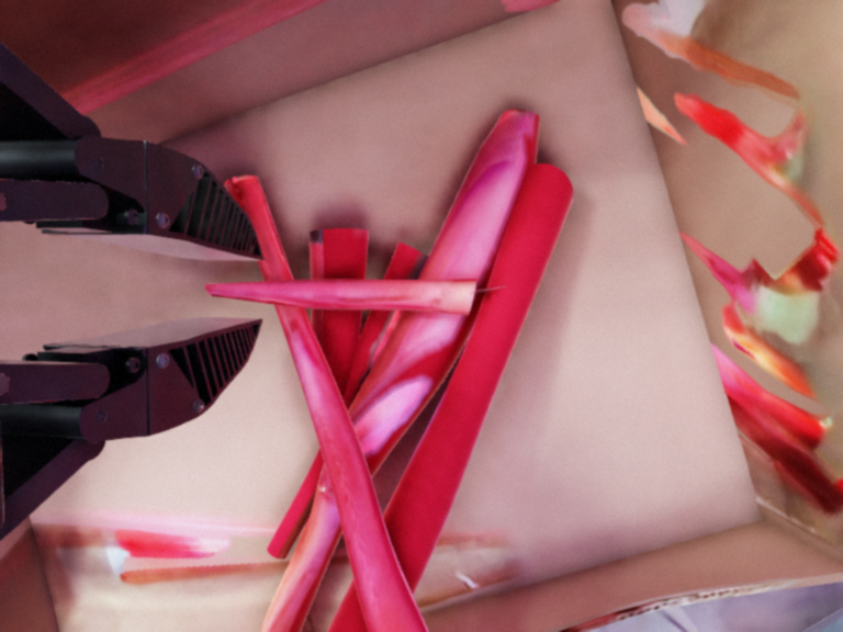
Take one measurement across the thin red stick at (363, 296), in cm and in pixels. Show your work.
Real size: about 9.6 cm
Edges: (216, 296), (473, 296)
Size in the image = 473 - 216 = 257 px
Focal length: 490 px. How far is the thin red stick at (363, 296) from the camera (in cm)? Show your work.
Distance from the camera = focal length * real size / size in the image = 490 * 9.6 / 257 = 18.3 cm
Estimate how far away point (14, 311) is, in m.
0.213
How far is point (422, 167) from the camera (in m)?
0.203
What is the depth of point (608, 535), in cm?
21.0
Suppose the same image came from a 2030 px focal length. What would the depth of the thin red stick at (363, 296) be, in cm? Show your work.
Distance from the camera = focal length * real size / size in the image = 2030 * 9.6 / 257 = 75.8 cm
